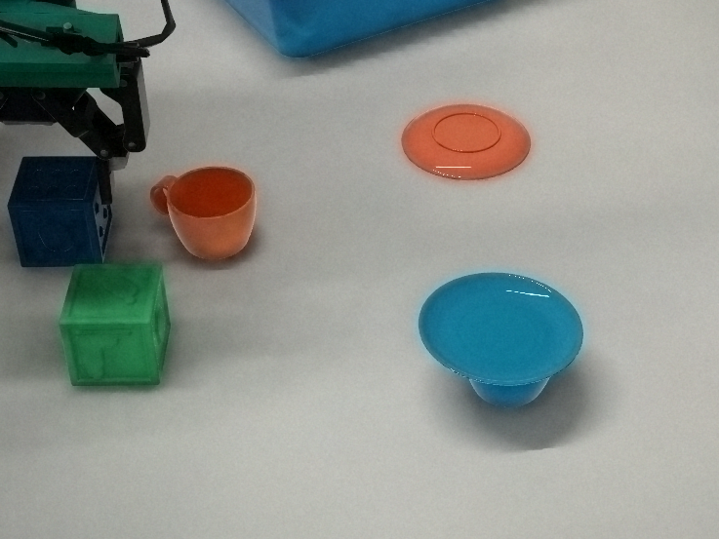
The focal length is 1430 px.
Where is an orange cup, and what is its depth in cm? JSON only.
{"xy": [209, 211], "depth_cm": 99.5}
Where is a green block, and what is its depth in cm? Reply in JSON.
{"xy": [114, 315], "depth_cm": 84.7}
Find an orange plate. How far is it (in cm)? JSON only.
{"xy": [461, 140], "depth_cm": 107.3}
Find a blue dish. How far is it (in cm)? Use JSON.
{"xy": [533, 343], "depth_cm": 85.4}
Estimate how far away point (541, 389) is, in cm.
86.9
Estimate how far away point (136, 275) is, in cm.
87.5
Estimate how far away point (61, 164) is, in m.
0.96
